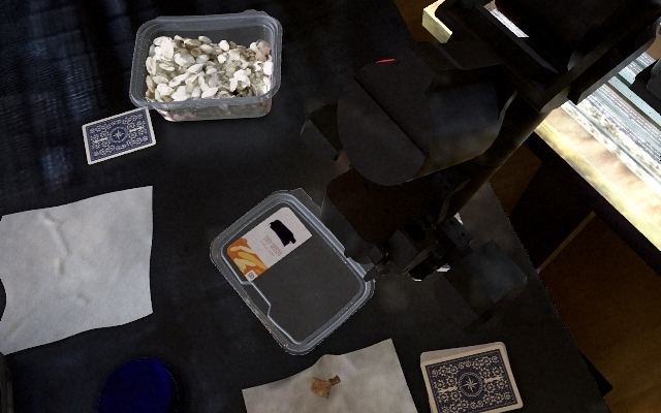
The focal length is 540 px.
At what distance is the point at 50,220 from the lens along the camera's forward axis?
2.144 feet

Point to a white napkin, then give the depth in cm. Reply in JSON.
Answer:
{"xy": [59, 250], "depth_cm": 64.1}

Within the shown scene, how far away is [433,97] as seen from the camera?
233 millimetres

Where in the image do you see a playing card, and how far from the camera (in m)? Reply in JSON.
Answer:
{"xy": [100, 144], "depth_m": 0.699}

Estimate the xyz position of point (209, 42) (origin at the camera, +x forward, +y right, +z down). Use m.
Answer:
(0.718, -0.160, -0.216)

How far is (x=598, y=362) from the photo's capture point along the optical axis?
4.135 feet

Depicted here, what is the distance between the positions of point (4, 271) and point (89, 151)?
17.3 centimetres

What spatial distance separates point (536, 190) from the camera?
81.6 cm

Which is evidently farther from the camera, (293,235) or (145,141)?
(145,141)

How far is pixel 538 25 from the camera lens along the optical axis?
0.864 ft

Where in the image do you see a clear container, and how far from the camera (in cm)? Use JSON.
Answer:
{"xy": [214, 27], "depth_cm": 70.1}

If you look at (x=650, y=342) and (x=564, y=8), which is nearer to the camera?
(x=564, y=8)

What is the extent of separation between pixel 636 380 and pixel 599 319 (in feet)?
0.493

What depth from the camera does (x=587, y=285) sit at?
4.383ft

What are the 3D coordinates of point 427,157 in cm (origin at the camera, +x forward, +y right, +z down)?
(23.8, 4.2, -2.1)

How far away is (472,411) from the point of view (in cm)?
54.2

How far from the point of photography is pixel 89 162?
2.257 feet

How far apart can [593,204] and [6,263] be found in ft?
2.404

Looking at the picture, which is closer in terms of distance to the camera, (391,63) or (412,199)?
(391,63)

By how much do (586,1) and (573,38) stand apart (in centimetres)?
1.6
